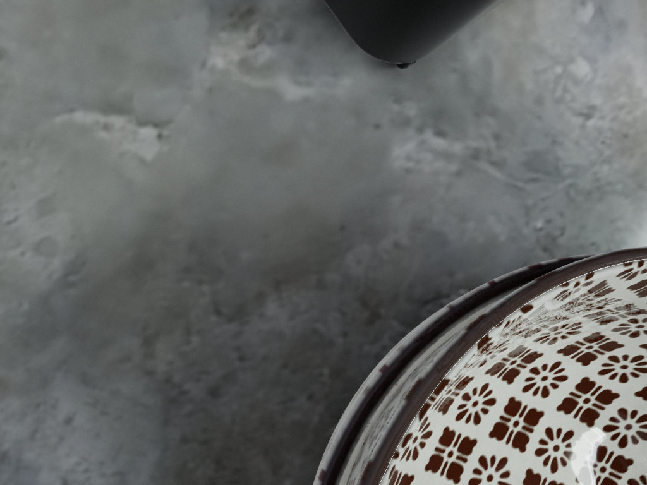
Can you tell how far point <253, 55> is from the camera (centimeters)? Answer in JSON. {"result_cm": 17.2}
What's the camera's distance to point <485, 264> (centimeters)? Answer in JSON. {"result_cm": 18.2}
More than 40 cm between the camera and point <0, 43>? Answer in JSON. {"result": false}
What's the z-distance of point <382, 160> from the camera (centimeters)? Answer in JSON. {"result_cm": 17.8}
What's the as-the-crow-flies distance from point <309, 441> to point <237, 101> (centimeters)? Answer in JSON. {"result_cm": 8.6}
Give me the range from the camera to point <309, 441>. I need it in centimeters. Answer in JSON. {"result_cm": 17.2}
Need depth of point <237, 101> from the camera. I need it in centimeters. Answer in JSON. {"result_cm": 17.1}
How far from point <0, 43> is point <382, 160> (centimeters)? Answer in JSON. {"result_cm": 9.5}
